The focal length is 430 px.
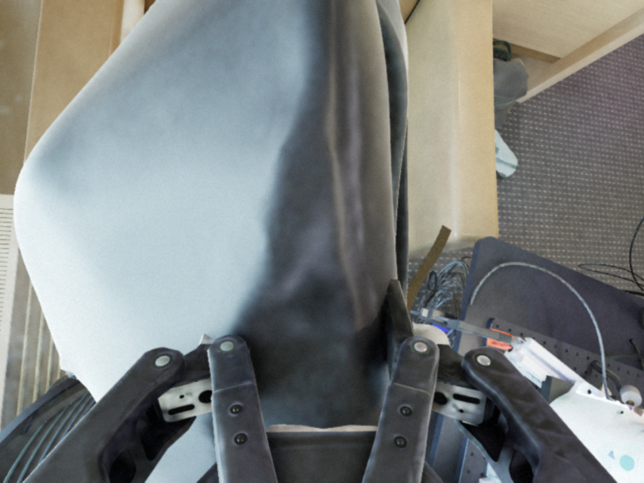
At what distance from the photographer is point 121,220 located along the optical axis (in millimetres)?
172

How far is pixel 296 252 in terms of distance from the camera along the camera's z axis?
132 millimetres

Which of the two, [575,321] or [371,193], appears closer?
[371,193]

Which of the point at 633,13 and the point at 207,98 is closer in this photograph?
the point at 207,98

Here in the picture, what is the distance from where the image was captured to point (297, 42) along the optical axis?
12.0cm

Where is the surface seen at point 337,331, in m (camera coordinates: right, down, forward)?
(0.005, 0.030, 0.143)

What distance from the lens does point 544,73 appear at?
1539 millimetres

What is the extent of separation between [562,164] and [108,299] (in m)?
1.908

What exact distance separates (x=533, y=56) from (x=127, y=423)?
1714 mm

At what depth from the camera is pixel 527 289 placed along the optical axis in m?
0.751

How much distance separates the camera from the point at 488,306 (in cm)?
72.1

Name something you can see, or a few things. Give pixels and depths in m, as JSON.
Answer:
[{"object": "grey cable", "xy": [548, 272], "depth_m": 0.713}]

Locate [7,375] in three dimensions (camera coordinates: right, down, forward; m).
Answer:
(-0.440, 0.187, 0.611)

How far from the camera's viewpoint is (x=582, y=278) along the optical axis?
79.4 cm

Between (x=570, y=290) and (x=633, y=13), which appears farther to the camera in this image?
(x=633, y=13)

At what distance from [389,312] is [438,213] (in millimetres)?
711

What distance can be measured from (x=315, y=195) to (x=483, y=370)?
0.234 feet

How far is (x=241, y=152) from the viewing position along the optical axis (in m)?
0.135
